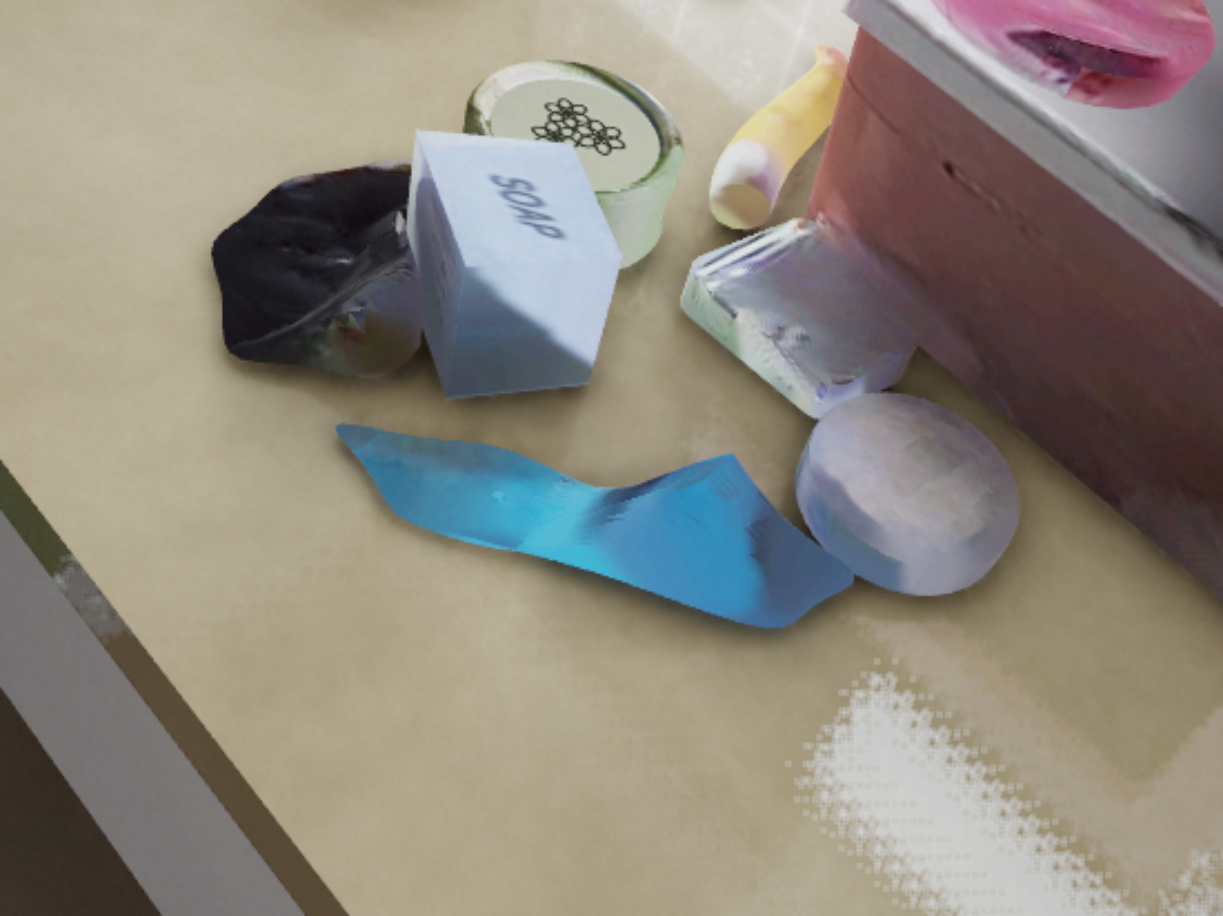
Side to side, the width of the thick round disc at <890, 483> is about 0.078 m.
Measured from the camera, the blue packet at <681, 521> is 0.406 m away.
